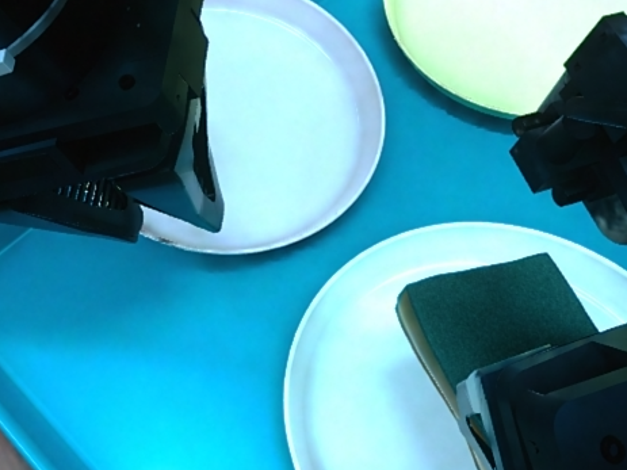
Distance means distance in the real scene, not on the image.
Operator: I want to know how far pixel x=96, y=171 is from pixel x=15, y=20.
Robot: 47 mm
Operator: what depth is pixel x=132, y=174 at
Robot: 185 mm
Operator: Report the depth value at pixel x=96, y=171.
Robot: 183 mm
